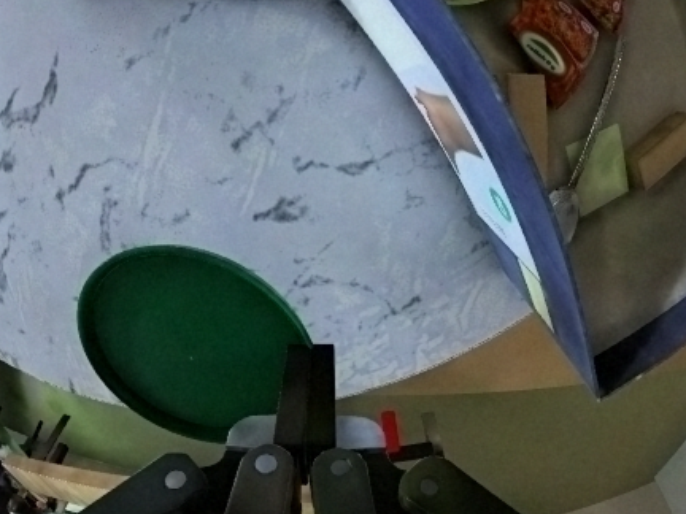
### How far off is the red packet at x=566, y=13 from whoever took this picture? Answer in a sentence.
The red packet at x=566, y=13 sits about 143mm away.

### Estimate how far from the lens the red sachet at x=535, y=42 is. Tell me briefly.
About 153mm.

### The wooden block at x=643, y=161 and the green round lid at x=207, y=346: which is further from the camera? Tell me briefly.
Farther: the wooden block

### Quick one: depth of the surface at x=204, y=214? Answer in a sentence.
It's 205mm away.

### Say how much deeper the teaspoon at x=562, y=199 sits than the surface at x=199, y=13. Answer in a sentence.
The gap is 47mm.

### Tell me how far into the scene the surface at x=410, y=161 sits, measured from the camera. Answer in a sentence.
That's 195mm.

